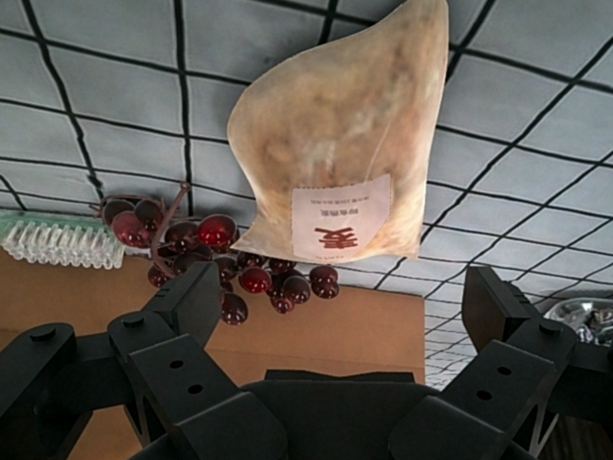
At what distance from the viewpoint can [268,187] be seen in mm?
167

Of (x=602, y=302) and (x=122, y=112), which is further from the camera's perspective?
(x=602, y=302)

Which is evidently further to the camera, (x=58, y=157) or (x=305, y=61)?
(x=58, y=157)

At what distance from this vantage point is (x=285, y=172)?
15.4cm

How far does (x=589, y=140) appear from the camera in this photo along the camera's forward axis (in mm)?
184

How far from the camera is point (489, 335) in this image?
117mm

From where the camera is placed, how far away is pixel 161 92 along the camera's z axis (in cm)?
17.9

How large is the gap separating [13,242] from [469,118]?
10.00 inches

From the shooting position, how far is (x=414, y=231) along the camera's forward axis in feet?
0.681

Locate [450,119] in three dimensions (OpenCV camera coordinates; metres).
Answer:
(0.062, -0.047, 0.180)

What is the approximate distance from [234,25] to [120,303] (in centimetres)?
22.1

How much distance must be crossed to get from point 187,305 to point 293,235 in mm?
75

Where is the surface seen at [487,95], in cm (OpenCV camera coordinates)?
(7.2, -5.3, 16.7)

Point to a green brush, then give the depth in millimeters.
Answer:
(34, 233), 265 millimeters

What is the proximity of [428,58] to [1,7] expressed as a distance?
14.1 centimetres

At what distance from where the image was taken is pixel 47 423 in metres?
0.102

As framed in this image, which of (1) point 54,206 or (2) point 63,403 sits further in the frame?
(1) point 54,206

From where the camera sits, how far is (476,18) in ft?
0.459
